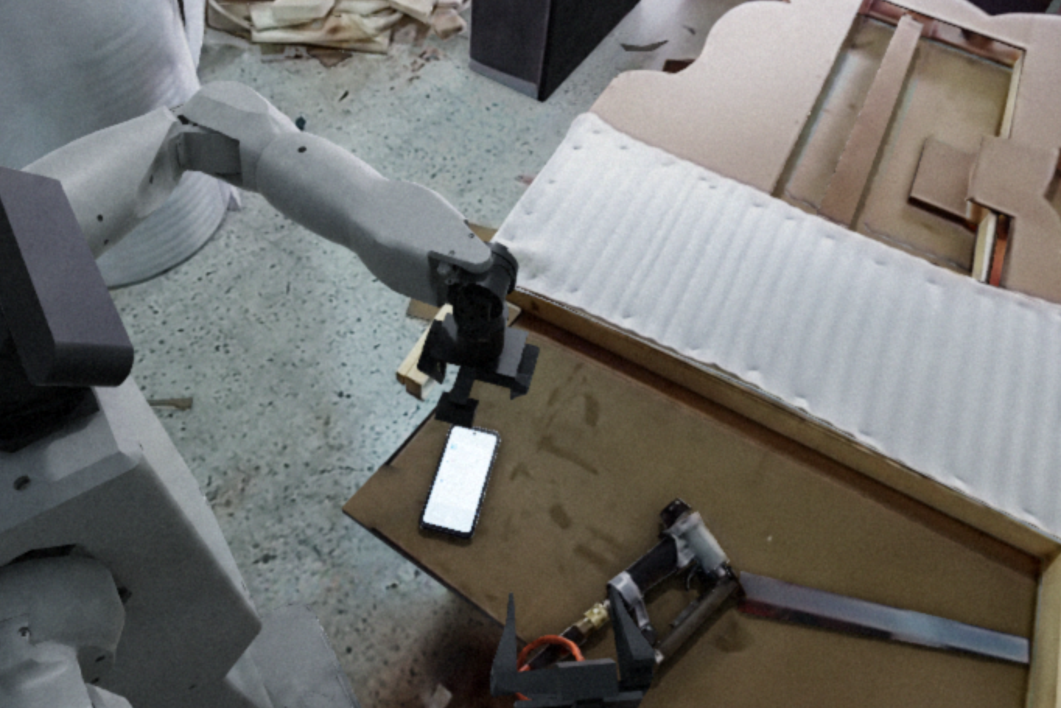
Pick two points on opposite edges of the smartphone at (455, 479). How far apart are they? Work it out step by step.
True size ≈ 8.1 cm
Endpoints: (434, 473), (486, 488)
Apparent size = √((486 − 434)² + (488 − 473)²) = 54 px
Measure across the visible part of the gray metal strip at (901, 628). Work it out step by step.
True size ≈ 39.8 cm
Endpoints: (745, 592), (1029, 658)
Apparent size = √((1029 − 745)² + (658 − 592)²) = 292 px
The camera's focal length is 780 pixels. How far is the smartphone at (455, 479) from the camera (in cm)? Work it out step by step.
Depth = focal length × true size ÷ apparent size = 780 × 8.1 ÷ 54 = 117.0 cm
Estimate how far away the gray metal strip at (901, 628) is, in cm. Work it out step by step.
Depth = focal length × true size ÷ apparent size = 780 × 39.8 ÷ 292 = 106.3 cm
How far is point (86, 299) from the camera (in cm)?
45.2
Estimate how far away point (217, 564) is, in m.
0.67
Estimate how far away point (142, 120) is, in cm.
91.4
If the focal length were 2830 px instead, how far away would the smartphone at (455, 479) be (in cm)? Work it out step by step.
Depth = focal length × true size ÷ apparent size = 2830 × 8.1 ÷ 54 = 424.5 cm
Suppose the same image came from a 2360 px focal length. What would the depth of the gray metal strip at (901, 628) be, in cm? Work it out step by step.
Depth = focal length × true size ÷ apparent size = 2360 × 39.8 ÷ 292 = 321.7 cm
